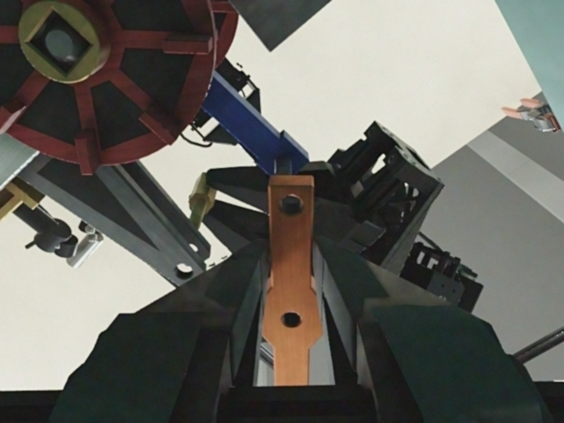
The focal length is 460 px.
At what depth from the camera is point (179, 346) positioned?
75 millimetres

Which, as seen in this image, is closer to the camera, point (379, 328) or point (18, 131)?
point (379, 328)

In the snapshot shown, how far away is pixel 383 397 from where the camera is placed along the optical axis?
0.07 meters

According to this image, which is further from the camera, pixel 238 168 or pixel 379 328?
pixel 238 168

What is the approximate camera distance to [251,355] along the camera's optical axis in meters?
0.12

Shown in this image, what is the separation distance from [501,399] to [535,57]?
29.08 inches

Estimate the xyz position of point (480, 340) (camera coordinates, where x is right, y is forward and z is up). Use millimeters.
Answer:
(32, 74, -21)

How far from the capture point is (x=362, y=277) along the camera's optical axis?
0.11m

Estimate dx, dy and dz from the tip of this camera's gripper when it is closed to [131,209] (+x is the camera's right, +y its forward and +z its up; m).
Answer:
(-0.057, 0.008, 0.011)

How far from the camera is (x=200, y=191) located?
225mm

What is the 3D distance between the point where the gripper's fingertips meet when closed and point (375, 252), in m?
0.12

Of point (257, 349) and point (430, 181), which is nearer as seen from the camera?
point (257, 349)

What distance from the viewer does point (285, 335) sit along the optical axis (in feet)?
0.56

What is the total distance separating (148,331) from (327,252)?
65 mm

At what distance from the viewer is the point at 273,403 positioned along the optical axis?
7.9 cm

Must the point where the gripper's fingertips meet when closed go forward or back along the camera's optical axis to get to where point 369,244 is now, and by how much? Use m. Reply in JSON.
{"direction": "forward", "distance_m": 0.096}

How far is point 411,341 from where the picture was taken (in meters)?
0.07

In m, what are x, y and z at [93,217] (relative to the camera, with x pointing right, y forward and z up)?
(-0.068, 0.167, -0.002)

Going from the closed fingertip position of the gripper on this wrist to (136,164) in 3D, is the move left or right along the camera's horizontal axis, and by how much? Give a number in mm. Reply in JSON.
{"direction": "left", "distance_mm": 57}

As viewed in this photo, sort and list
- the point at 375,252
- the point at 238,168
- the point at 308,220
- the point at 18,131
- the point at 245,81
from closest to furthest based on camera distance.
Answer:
1. the point at 18,131
2. the point at 308,220
3. the point at 238,168
4. the point at 375,252
5. the point at 245,81

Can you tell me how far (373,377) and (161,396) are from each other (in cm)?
3.2

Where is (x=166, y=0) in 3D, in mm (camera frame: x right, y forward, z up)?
(-27, 107, 49)

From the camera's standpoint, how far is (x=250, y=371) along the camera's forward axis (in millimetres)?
118

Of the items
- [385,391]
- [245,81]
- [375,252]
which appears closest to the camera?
[385,391]

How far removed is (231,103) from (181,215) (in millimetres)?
51

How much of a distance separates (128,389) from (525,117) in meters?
1.00
